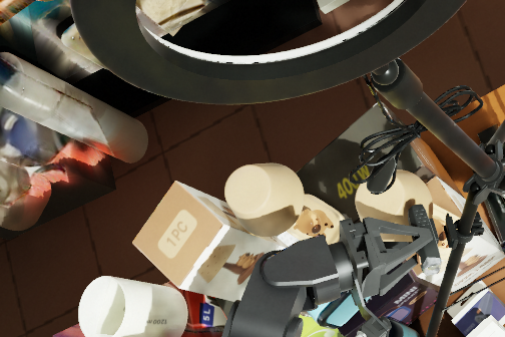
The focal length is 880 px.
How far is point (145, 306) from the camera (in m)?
1.256
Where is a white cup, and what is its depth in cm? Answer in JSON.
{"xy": [133, 309], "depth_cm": 123.1}
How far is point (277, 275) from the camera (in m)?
0.967
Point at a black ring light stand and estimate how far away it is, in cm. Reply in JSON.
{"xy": [269, 72], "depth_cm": 61.9}
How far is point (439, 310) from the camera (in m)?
1.229
